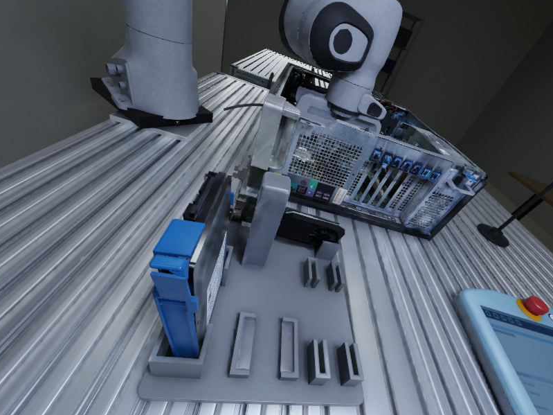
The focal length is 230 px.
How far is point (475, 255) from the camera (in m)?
0.53
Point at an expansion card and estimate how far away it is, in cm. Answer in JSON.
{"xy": [291, 221], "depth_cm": 30.7}
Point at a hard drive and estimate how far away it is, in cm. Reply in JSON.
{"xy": [186, 311], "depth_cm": 14.0}
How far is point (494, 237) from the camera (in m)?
0.61
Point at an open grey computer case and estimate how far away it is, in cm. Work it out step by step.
Pixel: (432, 166)
Endpoints: (259, 124), (485, 185)
Size in the image = √((485 - 259)² + (185 - 124)²) = 234 px
True size ≈ 42.6 cm
Distance from the camera = focal length · true size / size in the image = 230 · 42.6 / 234 = 41.9 cm
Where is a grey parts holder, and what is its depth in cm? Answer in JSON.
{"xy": [303, 319], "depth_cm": 27.7}
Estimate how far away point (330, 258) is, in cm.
35.9
